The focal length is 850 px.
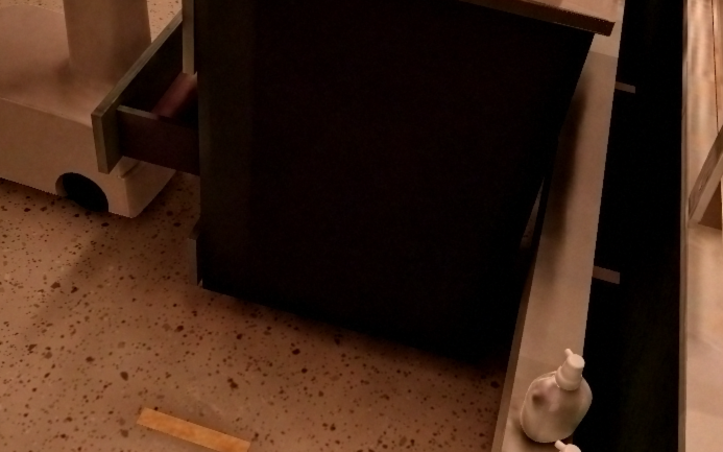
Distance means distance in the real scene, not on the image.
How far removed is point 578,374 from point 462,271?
469 mm

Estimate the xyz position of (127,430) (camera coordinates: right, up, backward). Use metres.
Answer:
(-0.442, -0.387, -1.607)

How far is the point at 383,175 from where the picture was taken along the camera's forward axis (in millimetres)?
1464

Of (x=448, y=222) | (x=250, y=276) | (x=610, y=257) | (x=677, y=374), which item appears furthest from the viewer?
(x=250, y=276)

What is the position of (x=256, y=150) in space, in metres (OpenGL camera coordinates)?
(-0.185, 0.132, -1.501)

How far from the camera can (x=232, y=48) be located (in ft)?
4.49

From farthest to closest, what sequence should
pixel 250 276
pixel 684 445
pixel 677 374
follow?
pixel 250 276, pixel 677 374, pixel 684 445

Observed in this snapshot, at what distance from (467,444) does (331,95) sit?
0.75 metres

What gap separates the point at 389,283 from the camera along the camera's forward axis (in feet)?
5.38

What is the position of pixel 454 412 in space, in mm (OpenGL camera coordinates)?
(188, -378, -1720)

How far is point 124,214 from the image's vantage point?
1.94 m

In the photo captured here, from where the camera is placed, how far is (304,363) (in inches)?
69.43

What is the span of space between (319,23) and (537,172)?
0.42 m

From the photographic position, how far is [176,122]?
1561 millimetres

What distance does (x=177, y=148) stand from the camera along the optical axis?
159.4 centimetres

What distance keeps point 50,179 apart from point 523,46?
1.18 m

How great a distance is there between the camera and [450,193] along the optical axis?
1.45 meters

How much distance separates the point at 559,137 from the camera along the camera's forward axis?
1.71 metres

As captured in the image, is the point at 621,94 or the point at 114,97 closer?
the point at 114,97

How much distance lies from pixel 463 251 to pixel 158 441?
26.53 inches

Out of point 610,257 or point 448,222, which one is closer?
point 448,222

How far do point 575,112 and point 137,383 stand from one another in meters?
1.05

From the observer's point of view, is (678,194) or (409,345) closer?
(678,194)
